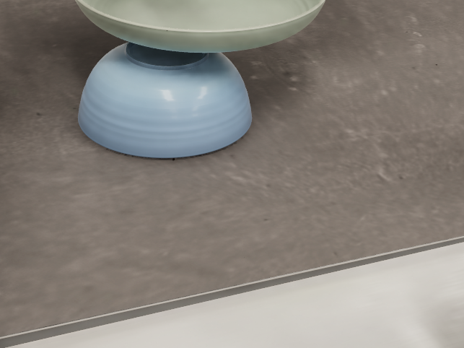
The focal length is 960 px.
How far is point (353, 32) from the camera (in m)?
0.96
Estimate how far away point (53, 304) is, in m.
0.55
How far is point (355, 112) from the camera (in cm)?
80.1
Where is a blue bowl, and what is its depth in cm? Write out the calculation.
Position in the image: (138, 89)
Edge pixels: (82, 93), (250, 113)
Size in the image = √((250 − 82)² + (113 − 93)²) = 169 px
Real size ≈ 12.7 cm
Depth = focal length × real size / size in the image = 960 × 12.7 / 169 = 72.1 cm
